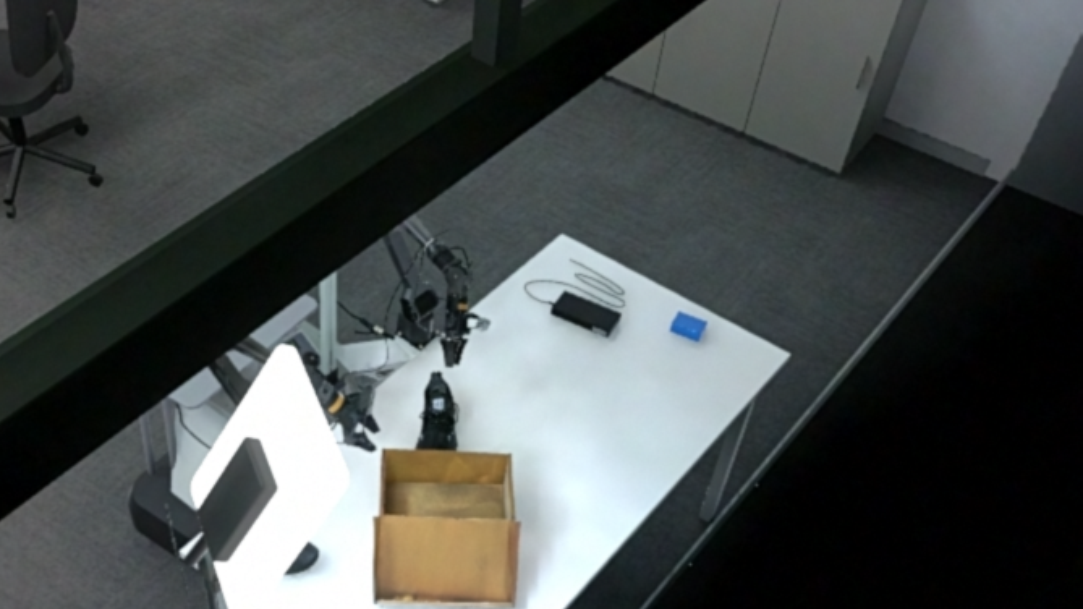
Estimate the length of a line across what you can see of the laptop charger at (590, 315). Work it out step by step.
Real span ≈ 19.2 cm
Endpoints: (556, 301), (616, 326)
Apparent span = √((616 - 556)² + (326 - 301)²) = 65 px
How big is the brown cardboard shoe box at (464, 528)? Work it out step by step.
Real span ≈ 34.2 cm
Endpoints: (374, 526), (519, 530)
Apparent span = √((519 - 374)² + (530 - 526)²) = 145 px
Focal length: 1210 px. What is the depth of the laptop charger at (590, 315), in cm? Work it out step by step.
Depth = focal length × real span / apparent span = 1210 × 19.2 / 65 = 357.4 cm
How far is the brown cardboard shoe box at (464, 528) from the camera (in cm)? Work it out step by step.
Depth = focal length × real span / apparent span = 1210 × 34.2 / 145 = 285.4 cm
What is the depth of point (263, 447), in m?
2.00
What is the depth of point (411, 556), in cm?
284.5
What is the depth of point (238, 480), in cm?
199.4
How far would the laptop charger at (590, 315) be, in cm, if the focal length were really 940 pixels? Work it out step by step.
Depth = focal length × real span / apparent span = 940 × 19.2 / 65 = 277.7 cm
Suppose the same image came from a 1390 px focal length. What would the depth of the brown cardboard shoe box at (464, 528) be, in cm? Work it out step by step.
Depth = focal length × real span / apparent span = 1390 × 34.2 / 145 = 327.8 cm
